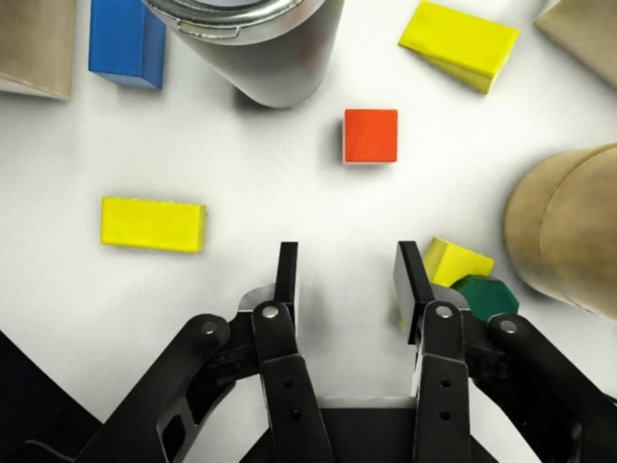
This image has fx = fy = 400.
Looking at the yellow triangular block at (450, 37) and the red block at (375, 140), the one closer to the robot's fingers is the red block.
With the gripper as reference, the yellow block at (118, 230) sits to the left.
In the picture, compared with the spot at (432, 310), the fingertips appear higher.
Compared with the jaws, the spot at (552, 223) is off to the right.
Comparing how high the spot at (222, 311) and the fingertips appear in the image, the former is lower.
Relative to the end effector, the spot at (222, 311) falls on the left.
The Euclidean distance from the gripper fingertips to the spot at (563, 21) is 186 mm.
